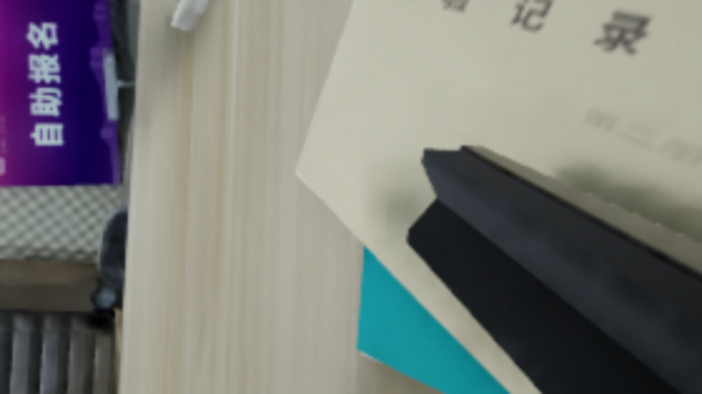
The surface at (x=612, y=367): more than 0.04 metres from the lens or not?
Yes.
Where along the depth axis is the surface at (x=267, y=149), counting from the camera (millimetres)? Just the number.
360
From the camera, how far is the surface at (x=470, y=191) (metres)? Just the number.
0.103
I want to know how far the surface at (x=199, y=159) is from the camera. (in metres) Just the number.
0.443
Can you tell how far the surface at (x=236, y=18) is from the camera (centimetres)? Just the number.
41.5
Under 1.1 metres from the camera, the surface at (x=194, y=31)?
Yes.
